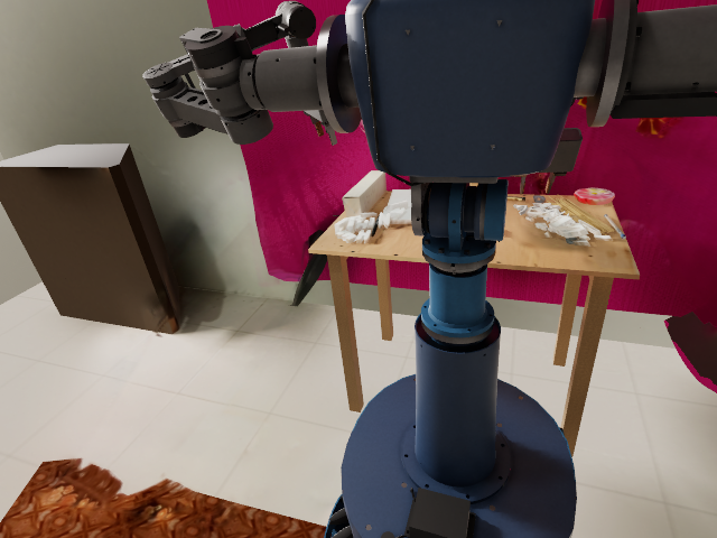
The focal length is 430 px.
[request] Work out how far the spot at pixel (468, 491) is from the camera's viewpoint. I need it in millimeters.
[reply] 914
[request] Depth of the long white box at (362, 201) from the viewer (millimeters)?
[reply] 1338
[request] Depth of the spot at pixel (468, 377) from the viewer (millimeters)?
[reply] 783
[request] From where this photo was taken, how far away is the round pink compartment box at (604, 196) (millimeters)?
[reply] 1264
